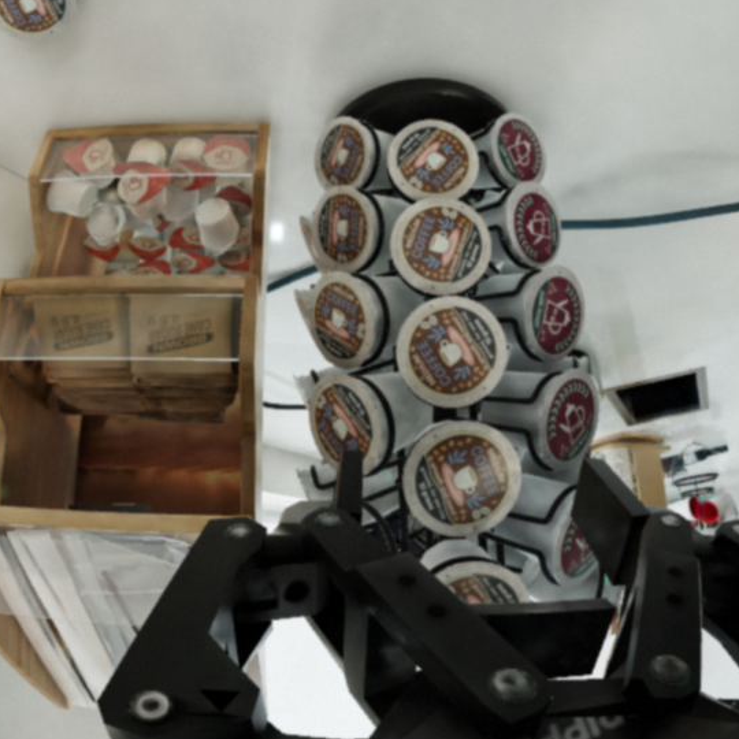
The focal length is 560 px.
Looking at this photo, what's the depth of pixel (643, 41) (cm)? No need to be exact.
approximately 29 cm
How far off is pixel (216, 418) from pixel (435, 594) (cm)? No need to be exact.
approximately 33 cm
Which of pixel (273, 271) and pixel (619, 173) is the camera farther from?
pixel (273, 271)
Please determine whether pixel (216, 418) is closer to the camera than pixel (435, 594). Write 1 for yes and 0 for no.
0
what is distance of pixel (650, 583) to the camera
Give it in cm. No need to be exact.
approximately 9 cm
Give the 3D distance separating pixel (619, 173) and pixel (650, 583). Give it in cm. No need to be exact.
approximately 42 cm
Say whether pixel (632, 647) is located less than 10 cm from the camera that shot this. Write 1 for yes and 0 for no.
1
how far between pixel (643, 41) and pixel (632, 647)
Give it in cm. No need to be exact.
approximately 36 cm
